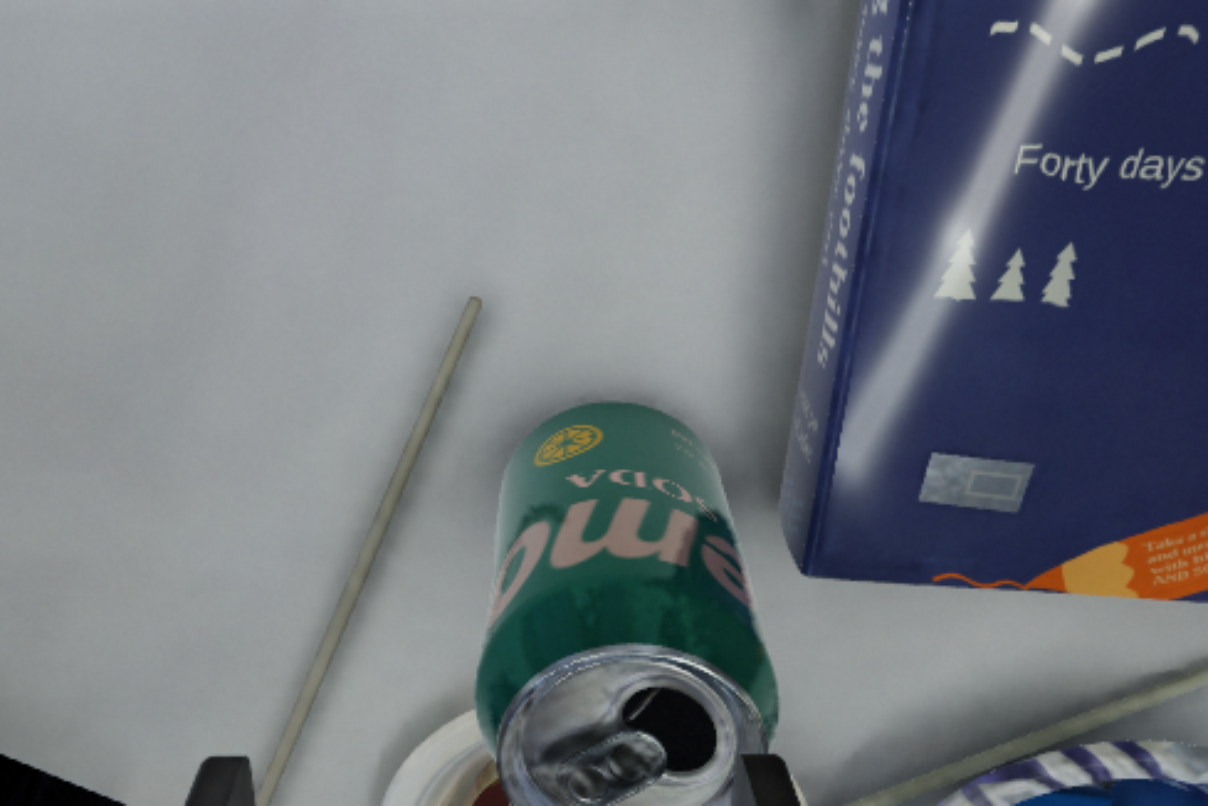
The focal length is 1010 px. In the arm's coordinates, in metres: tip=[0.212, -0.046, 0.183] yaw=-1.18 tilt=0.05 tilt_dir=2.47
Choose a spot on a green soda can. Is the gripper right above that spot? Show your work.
Green soda can: at (641, 555)
Where the gripper would land: (528, 401)
Offset right in the image ≈ 0.026 m
Offset up in the image ≈ 0.003 m
Image right, in the arm's axes = (cos(yaw), sin(yaw)) = (cos(-1.18), sin(-1.18)) = (0.381, -0.925)
Image up, in the arm's axes = (-sin(yaw), cos(yaw)) = (0.925, 0.381)
Move = offset right * image right + offset up * image up = 0.026 * (0.381, -0.925) + 0.003 * (0.925, 0.381) = (0.013, -0.023) m
Target = tip + move = (0.212, -0.046) + (0.013, -0.023) = (0.225, -0.069) m
Length of the move = sqrt(0.013^2 + (-0.023)^2) = 0.026 m
Lined up (within 0.02 m)? 0.026 >= 0.02, so no
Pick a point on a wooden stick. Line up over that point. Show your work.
Wooden stick: at (361, 569)
Where the gripper would land: (528, 401)
Offset right in the image ≈ -0.052 m
Offset up in the image ≈ -0.055 m
Image right, in the arm's axes = (cos(yaw), sin(yaw)) = (cos(-1.18), sin(-1.18)) = (0.381, -0.925)
Image up, in the arm's axes = (-sin(yaw), cos(yaw)) = (0.925, 0.381)
Move = offset right * image right + offset up * image up = -0.052 * (0.381, -0.925) + (-0.055) * (0.925, 0.381) = (-0.071, 0.027) m
Target = tip + move = (0.212, -0.046) + (-0.071, 0.027) = (0.141, -0.019) m
Length of the move = sqrt((-0.071)^2 + 0.027^2) = 0.076 m
Lined up before the move (within 0.02 m)? 0.076 >= 0.02, so no
